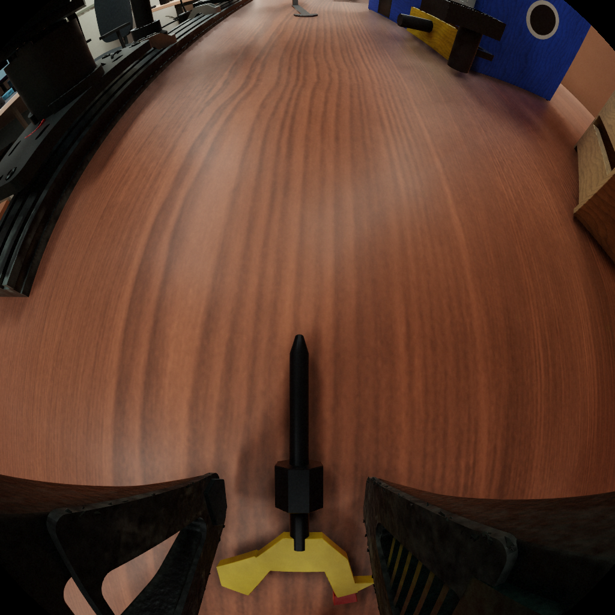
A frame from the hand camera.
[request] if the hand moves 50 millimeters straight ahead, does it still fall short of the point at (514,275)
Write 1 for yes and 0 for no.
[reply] 0
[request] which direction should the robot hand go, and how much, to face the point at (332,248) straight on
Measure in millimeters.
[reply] 14 millimeters right and 82 millimeters up should do it.
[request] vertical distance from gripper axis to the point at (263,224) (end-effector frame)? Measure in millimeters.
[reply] Moving 94 millimeters up aligns it.
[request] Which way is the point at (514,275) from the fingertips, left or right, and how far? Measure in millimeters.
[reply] About 101 millimeters right.
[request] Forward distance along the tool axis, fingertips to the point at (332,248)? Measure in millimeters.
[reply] It's 32 millimeters.
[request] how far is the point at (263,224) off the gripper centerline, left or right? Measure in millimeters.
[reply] Maybe 14 millimeters left.
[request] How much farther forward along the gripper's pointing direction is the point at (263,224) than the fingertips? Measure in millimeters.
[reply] I'd say 35 millimeters.
